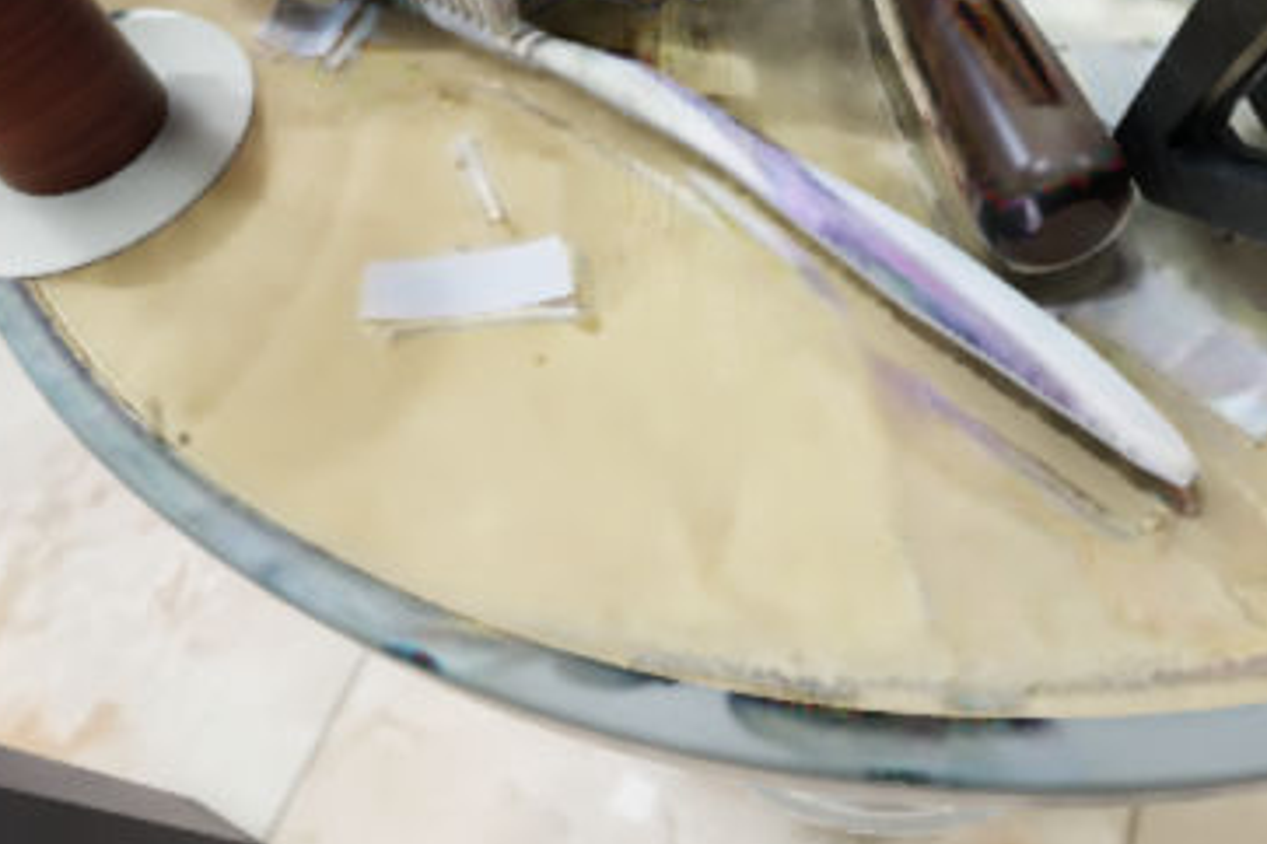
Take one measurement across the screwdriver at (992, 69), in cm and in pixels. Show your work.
Physical size ≈ 2.0 cm
Edges: (917, 107), (1049, 41)
Apparent size = √((1049 − 917)² + (107 − 41)²) = 148 px
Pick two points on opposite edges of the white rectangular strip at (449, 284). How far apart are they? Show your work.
Physical size ≈ 3.0 cm
Edges: (361, 298), (569, 267)
Apparent size = √((569 − 361)² + (298 − 267)²) = 210 px
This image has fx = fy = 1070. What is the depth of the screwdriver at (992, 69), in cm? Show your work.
Distance = focal length × physical size ÷ apparent size = 1070 × 2.0 ÷ 148 = 14.5 cm
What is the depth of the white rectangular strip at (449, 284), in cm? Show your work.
Distance = focal length × physical size ÷ apparent size = 1070 × 3.0 ÷ 210 = 15.3 cm
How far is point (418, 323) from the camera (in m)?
0.15
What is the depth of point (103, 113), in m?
0.17
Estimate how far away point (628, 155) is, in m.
0.17
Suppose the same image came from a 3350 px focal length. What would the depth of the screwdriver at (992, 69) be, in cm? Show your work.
Distance = focal length × physical size ÷ apparent size = 3350 × 2.0 ÷ 148 = 45.3 cm
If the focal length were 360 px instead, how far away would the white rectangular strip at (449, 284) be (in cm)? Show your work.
Distance = focal length × physical size ÷ apparent size = 360 × 3.0 ÷ 210 = 5.1 cm
